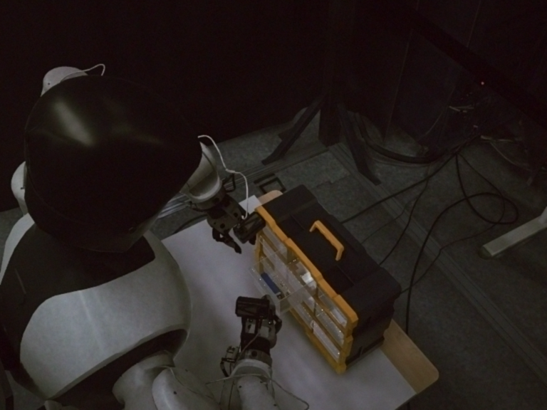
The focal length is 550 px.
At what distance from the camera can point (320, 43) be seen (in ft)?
9.139

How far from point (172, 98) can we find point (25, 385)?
6.167 ft

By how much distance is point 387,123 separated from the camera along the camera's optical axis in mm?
2778

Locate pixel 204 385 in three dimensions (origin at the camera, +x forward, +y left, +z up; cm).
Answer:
(80.7, 10.1, -26.6)

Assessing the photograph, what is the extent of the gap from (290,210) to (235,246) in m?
0.185

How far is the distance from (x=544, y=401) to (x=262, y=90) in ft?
6.070

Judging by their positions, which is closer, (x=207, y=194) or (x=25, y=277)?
(x=25, y=277)

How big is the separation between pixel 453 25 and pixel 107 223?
6.813ft

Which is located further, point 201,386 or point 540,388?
point 540,388

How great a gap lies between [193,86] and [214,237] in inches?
58.64

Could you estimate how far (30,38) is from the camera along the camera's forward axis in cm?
205.1

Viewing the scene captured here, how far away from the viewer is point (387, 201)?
8.592 feet

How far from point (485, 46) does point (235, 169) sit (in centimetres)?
128.4

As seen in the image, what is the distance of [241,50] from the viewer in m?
2.533

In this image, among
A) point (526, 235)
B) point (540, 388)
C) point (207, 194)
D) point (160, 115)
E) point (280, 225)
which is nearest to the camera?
point (160, 115)

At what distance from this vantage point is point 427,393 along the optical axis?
2.044 meters

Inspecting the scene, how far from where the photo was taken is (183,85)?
2536 millimetres

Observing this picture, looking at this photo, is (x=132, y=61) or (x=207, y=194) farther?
(x=132, y=61)

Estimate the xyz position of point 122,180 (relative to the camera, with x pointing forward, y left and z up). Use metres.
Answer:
(0.633, 0.175, 0.028)

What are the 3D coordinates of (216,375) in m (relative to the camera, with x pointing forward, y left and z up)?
(1.431, 0.148, -0.446)

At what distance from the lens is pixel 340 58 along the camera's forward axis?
2.440 metres

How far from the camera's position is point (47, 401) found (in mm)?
1126

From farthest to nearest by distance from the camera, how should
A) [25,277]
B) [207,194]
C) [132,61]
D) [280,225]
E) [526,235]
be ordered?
[526,235] → [132,61] → [280,225] → [207,194] → [25,277]
